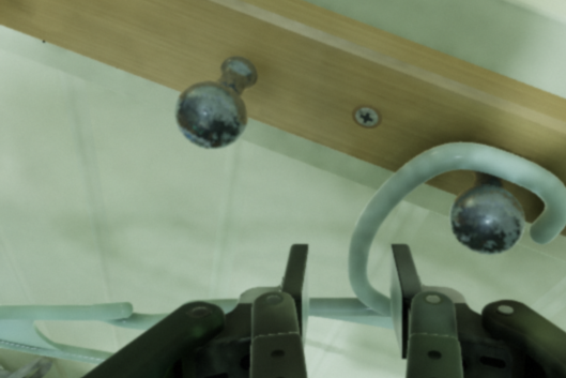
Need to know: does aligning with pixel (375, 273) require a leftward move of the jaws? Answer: Nope.
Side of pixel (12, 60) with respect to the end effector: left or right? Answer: To center on pixel (12, 60), the arm must translate left.
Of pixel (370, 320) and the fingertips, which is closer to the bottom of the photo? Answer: Pixel (370, 320) is nearer the bottom of the photo than the fingertips.
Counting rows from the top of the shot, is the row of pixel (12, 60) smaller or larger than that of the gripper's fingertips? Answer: The row number is smaller for pixel (12, 60).
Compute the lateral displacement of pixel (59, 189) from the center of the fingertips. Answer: The arm's lateral step to align the jaws with pixel (59, 189) is 171 millimeters to the left.
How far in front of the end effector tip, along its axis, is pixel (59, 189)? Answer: The forward distance from the fingertips along the approach axis to pixel (59, 189) is 111 millimeters.
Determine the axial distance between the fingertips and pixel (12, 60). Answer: In the gripper's forward direction, the gap from the tips to pixel (12, 60) measures 59 millimeters.
